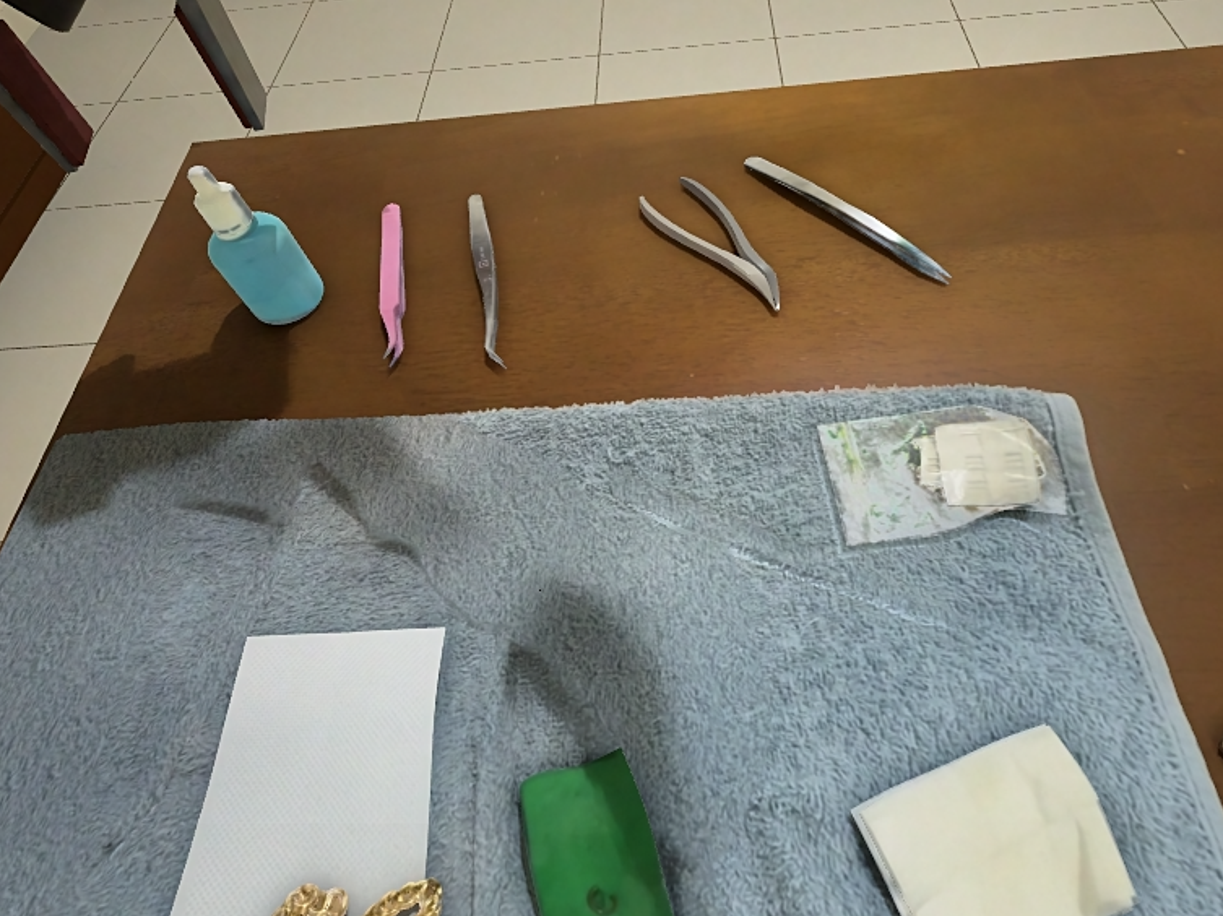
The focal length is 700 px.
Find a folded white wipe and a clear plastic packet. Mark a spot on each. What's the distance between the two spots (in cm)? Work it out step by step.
Folded white wipe: at (972, 877), depth ≈ 18.3 cm
Clear plastic packet: at (944, 445), depth ≈ 24.2 cm
Gap across the image ≈ 11.7 cm
Depth gap = 24.2 - 18.3 = 5.9 cm
Straight-line distance = sqrt(gap across the image^2 + depth gap^2) = sqrt(11.7^2 + 5.9^2) = 13.1 cm
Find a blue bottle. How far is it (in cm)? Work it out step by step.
Position in the image: (268, 293)
Edge pixels: (245, 238), (299, 319)
Apparent size = sqrt((299 - 245)^2 + (319 - 238)^2) = 97 px
Physical size ≈ 4.2 cm
Distance from the camera = focal length * physical size / apparent size = 700 * 4.2 / 97 = 30.3 cm
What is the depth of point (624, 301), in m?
0.32
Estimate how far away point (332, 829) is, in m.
0.21
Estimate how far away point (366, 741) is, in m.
0.21
